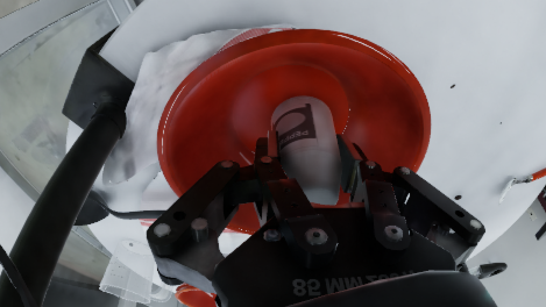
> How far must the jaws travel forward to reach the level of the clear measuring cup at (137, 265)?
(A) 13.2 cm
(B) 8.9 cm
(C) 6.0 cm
C
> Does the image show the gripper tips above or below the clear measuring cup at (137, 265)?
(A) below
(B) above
B
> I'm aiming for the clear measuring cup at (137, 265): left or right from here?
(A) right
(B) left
B
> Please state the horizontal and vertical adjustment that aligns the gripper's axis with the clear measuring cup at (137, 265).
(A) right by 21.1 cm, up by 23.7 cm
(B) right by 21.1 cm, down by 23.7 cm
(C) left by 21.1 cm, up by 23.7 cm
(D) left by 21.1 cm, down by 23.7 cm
D
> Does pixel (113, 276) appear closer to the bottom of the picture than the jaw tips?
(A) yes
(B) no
A
